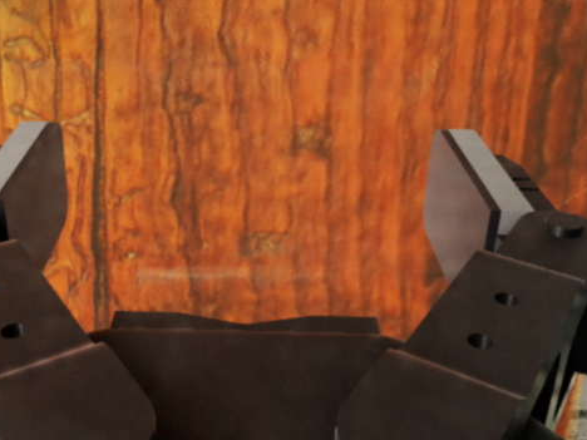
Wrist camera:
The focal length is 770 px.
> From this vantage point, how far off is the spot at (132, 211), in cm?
49.7 cm
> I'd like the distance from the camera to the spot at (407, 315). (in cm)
53.5 cm
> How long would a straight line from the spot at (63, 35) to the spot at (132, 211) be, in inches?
4.8 in
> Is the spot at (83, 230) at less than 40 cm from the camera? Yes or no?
no
